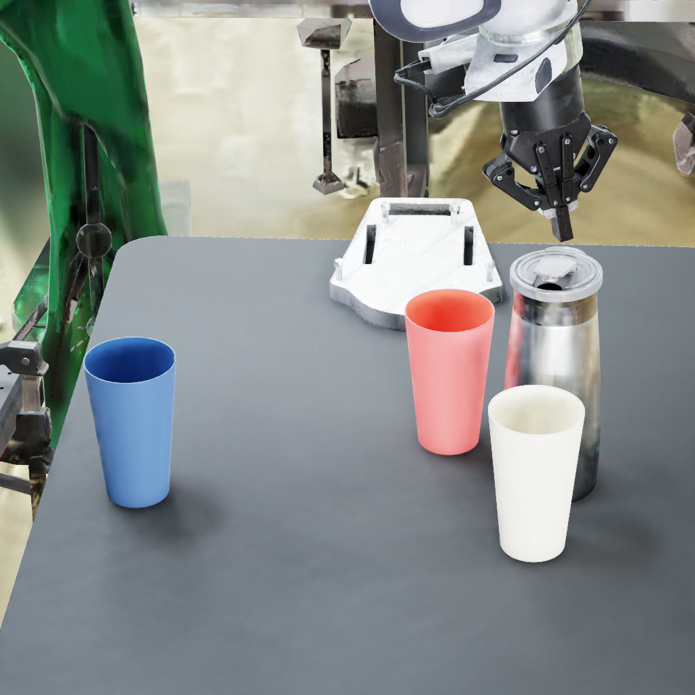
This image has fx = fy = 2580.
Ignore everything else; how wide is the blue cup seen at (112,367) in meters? approx. 0.08 m
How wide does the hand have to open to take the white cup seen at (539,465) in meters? approx. 0.07 m
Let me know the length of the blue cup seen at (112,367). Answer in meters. approx. 0.16 m
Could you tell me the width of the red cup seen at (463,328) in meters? approx. 0.07 m
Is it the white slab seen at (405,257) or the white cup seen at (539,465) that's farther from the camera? the white slab
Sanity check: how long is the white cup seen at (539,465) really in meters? approx. 0.16 m
